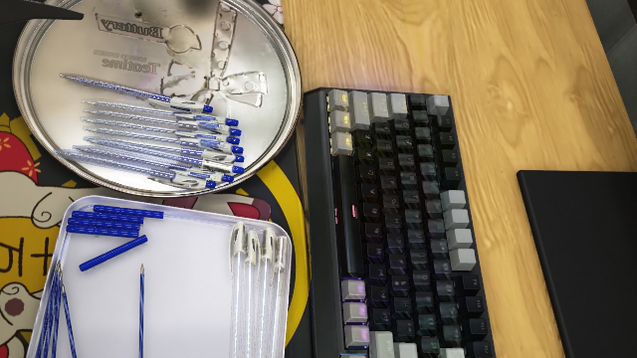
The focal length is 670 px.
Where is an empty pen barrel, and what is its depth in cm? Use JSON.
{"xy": [250, 266], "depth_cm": 54.9}
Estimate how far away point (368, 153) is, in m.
0.61
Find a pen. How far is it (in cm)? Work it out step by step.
Pixel: (223, 169)
Edge pixels: (82, 138), (233, 169)
Span in the image = √((233 − 82)² + (169 − 138)²) = 154 px
True span ≈ 12.8 cm
Depth = focal length × true span / span in the image = 670 × 12.8 / 154 = 55.7 cm
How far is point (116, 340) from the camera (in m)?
0.51
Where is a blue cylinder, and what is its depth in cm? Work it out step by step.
Pixel: (103, 223)
Edge pixels: (67, 220), (140, 227)
Span in the image = √((140 − 67)² + (227 − 220)²) = 73 px
True span ≈ 5.6 cm
Depth = focal length × true span / span in the image = 670 × 5.6 / 73 = 51.4 cm
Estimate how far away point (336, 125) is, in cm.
61.2
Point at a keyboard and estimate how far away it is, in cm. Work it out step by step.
Pixel: (399, 280)
Edge pixels: (309, 227), (471, 218)
Span in the image = √((471 − 309)² + (227 − 218)²) = 162 px
True span ≈ 14.3 cm
Depth = focal length × true span / span in the image = 670 × 14.3 / 162 = 59.1 cm
